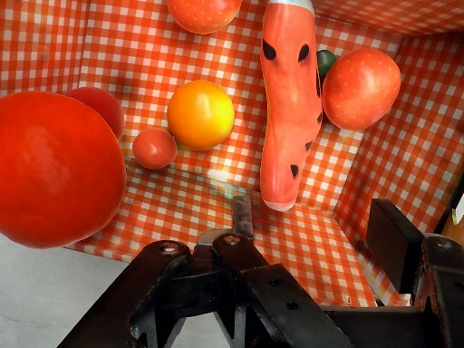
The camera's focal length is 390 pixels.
the spot at (276, 193) L-R distance from jaws:
Left by 0.5 cm.
distance, fingertips to the yellow-orange round fruit near (211, 120):
10.8 cm.
the toy strawberry near (372, 88) sideways distance from gripper:
Right by 4.7 cm.
lateral correction for the spot at (101, 100):
Left.
the red toy watermelon slice near (303, 116) offset from the jaw tips along pointing direction:
7.2 cm.
TCP to the spot at (276, 193) along tool axis:
7.1 cm.
